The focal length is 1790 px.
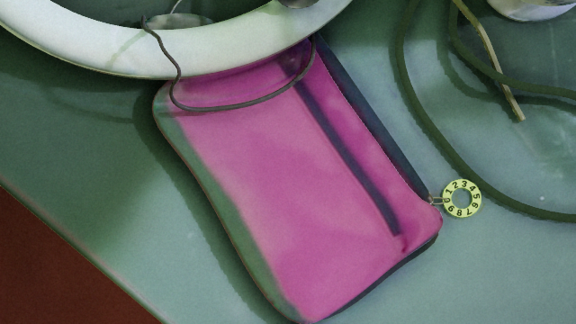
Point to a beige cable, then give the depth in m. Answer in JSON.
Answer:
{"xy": [464, 9], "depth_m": 1.007}

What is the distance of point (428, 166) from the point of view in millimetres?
1019

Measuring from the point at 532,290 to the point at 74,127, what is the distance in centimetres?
27.7

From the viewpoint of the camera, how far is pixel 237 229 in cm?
99.9

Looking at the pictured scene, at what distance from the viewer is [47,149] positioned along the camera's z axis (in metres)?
1.024

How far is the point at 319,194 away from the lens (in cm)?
99.8

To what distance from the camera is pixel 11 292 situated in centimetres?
167.9

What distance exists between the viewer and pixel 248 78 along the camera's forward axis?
1011mm

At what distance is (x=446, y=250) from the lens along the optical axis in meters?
1.010

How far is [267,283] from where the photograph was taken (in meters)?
0.994

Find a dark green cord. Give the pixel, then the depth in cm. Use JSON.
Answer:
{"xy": [400, 33], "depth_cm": 102.7}

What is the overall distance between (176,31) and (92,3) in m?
0.066

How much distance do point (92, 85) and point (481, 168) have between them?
228 millimetres

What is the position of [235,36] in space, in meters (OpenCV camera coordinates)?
(-0.029, -0.070, 0.996)

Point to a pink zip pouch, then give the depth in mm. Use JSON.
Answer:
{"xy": [289, 166], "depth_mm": 1001}

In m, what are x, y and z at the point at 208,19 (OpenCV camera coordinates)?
(-0.046, -0.082, 1.031)

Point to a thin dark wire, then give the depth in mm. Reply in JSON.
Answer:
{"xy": [164, 22], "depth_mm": 1027}

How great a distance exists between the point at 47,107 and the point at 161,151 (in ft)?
0.233
